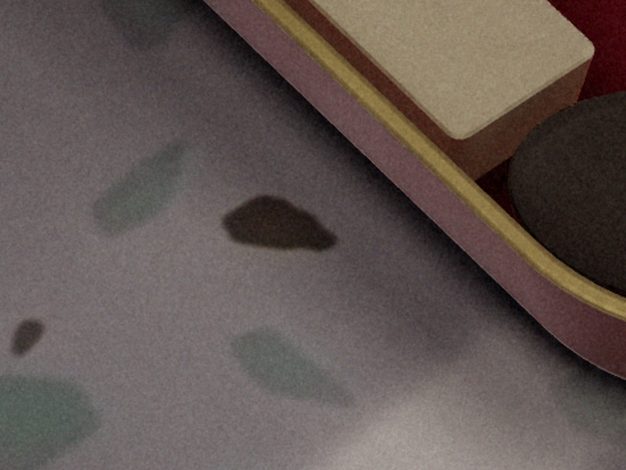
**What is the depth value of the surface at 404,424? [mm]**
Its depth is about 533 mm.

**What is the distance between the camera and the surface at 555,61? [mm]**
Somewhere near 543 mm.

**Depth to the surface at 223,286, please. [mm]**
Roughly 543 mm.

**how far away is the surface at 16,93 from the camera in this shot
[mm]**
Its depth is about 558 mm.

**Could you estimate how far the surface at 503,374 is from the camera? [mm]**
537 mm, roughly.

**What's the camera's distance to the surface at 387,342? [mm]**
The camera is 539 mm from the surface at 387,342.

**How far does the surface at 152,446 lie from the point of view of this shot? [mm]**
The camera is 531 mm from the surface at 152,446.

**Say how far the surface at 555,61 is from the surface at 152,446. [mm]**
Somewhere around 61 mm.

